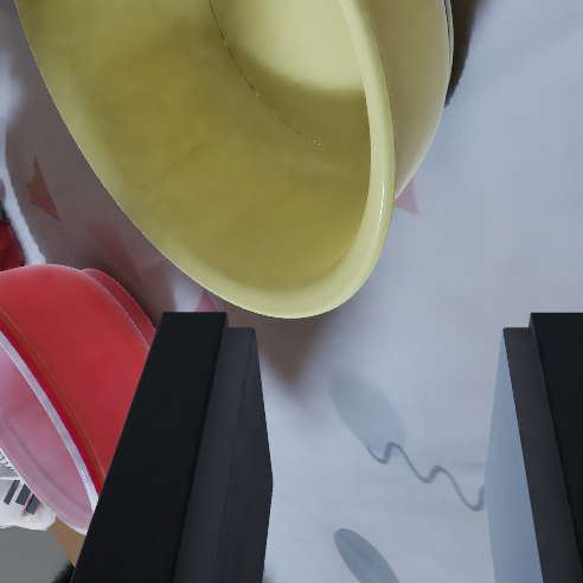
left or right from the gripper to the point at (135,178) - left
the point at (135,178) forward distance from tips along the tool axis - 11 cm
the point at (398,559) fingertip range - 22 cm
